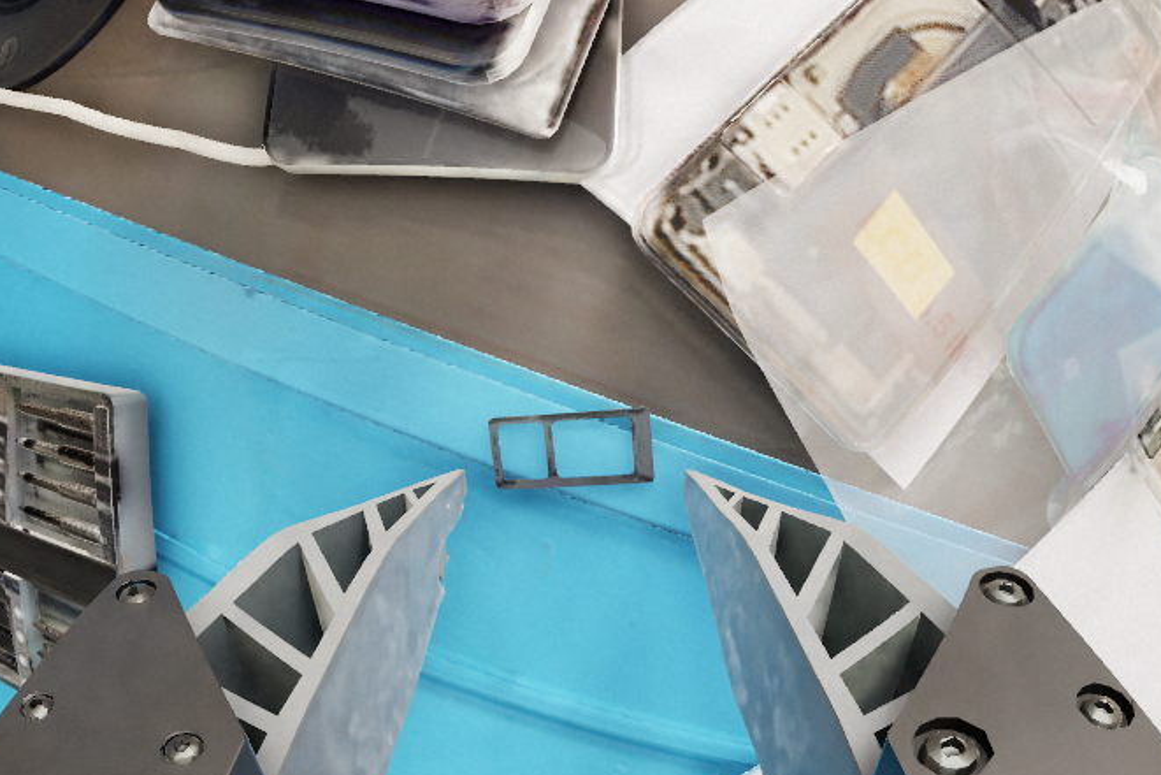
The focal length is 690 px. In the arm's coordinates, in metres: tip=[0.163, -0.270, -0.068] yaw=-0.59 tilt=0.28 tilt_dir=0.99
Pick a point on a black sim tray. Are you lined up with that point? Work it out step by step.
Black sim tray: at (640, 440)
Going straight down, the gripper lands at: (576, 468)
Error right in the picture ≈ 0.012 m
Error up in the picture ≈ 0.006 m
Picture right, in the arm's axes = (cos(yaw), sin(yaw)) = (cos(-0.59), sin(-0.59)) = (0.831, -0.556)
Picture up, in the arm's axes = (-sin(yaw), cos(yaw)) = (0.556, 0.831)
Move = error right × picture right + error up × picture up = 0.012 × (0.831, -0.556) + 0.006 × (0.556, 0.831) = (0.013, -0.002) m
New position = tip + move = (0.163, -0.270) + (0.013, -0.002) = (0.176, -0.272) m
Distance to move = √(0.013² + (-0.002)²) = 0.013 m
Lined up (within 0.02 m)? 0.013 < 0.02, so yes
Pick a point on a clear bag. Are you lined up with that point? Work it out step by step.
Clear bag: at (959, 292)
Going straight down, the gripper lands at: (576, 468)
Error right in the picture ≈ 0.075 m
Error up in the picture ≈ 0.034 m
Picture right, in the arm's axes = (cos(yaw), sin(yaw)) = (cos(-0.59), sin(-0.59)) = (0.831, -0.556)
Picture up, in the arm's axes = (-sin(yaw), cos(yaw)) = (0.556, 0.831)
Move = error right × picture right + error up × picture up = 0.075 × (0.831, -0.556) + 0.034 × (0.556, 0.831) = (0.081, -0.013) m
New position = tip + move = (0.163, -0.270) + (0.081, -0.013) = (0.244, -0.283) m
Distance to move = √(0.081² + (-0.013)²) = 0.082 m
Lined up (within 0.02 m)? 0.082 ≥ 0.02, so no
